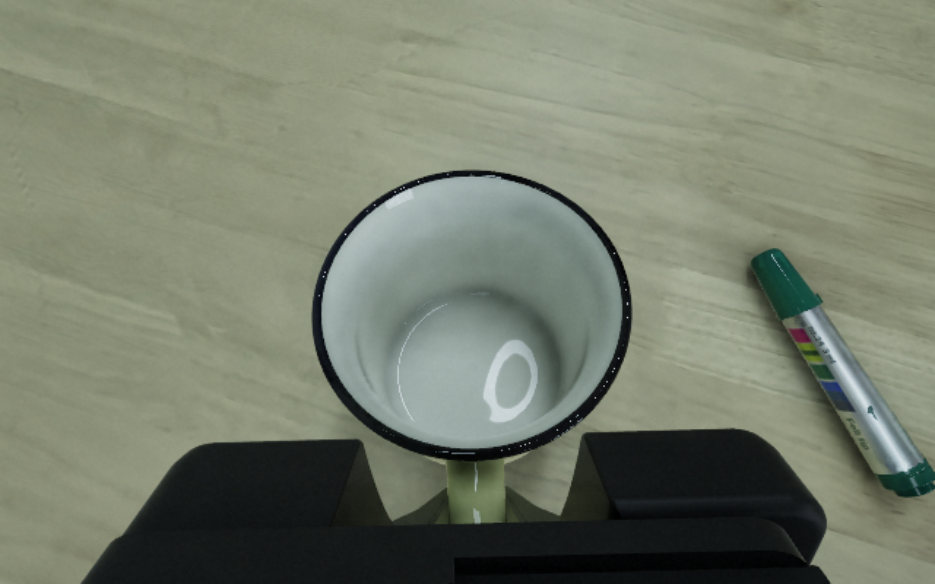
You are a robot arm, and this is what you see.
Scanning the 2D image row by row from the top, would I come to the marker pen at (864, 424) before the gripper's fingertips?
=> yes
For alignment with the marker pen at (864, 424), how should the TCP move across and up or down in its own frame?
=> 171 millimetres to the right, 14 millimetres down
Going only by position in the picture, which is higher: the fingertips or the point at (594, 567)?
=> the fingertips
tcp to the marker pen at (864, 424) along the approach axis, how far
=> ~49 millimetres
